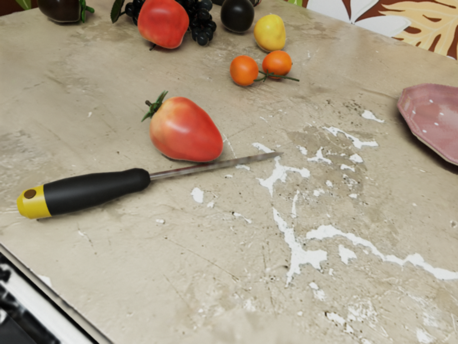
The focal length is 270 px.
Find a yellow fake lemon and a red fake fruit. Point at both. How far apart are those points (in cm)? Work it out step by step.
Yellow fake lemon: pixel (265, 30), depth ≈ 43.0 cm
Red fake fruit: pixel (163, 20), depth ≈ 37.8 cm
Offset in the image plane ≈ 15.0 cm
Depth offset = 43.0 − 37.8 = 5.2 cm
Total distance = √(offset in the image plane² + depth offset²) = √(15.0² + 5.2²) = 15.9 cm
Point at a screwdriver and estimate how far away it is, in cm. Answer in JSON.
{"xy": [88, 187], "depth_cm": 21.5}
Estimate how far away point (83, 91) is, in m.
0.335
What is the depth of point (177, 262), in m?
0.213
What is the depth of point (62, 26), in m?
0.435
